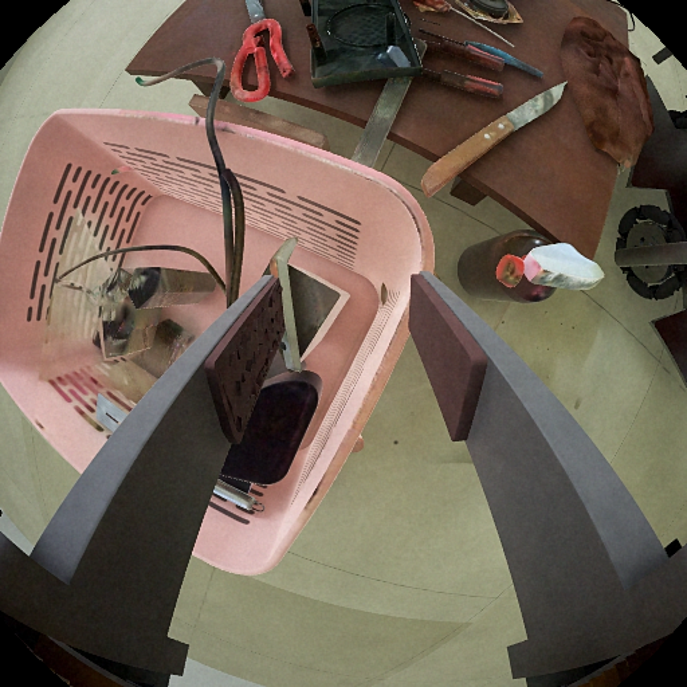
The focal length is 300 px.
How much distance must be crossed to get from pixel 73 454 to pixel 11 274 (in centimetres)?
24.4

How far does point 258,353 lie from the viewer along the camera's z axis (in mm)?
71

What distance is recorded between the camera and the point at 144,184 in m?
0.34

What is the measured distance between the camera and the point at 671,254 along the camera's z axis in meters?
0.15

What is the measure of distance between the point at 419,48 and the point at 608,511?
338 millimetres

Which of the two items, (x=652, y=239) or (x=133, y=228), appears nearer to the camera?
(x=652, y=239)

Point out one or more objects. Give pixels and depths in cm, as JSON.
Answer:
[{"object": "dark cord", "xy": [232, 251], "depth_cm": 16.0}, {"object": "brown cloth", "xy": [608, 130], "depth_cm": 17.8}, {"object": "wooden handled knife", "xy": [529, 109], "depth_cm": 19.2}, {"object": "red black pliers", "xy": [464, 79], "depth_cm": 18.4}, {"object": "black plastic housing", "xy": [346, 28], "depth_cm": 18.2}]

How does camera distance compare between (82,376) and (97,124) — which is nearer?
(97,124)

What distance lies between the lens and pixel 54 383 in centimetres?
27.0

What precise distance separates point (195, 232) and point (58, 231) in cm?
21.1

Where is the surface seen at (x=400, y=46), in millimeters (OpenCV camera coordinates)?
(53, -275, 180)

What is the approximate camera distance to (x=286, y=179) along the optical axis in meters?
0.19

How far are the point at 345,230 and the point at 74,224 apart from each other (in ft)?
1.24

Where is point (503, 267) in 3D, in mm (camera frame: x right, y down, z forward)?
(108, -51, 180)

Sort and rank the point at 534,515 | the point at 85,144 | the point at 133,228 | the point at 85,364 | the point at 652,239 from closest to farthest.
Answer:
the point at 534,515 → the point at 85,144 → the point at 652,239 → the point at 85,364 → the point at 133,228

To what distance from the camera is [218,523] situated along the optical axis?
251mm

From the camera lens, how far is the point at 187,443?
0.130 ft

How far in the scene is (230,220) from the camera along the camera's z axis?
0.504ft
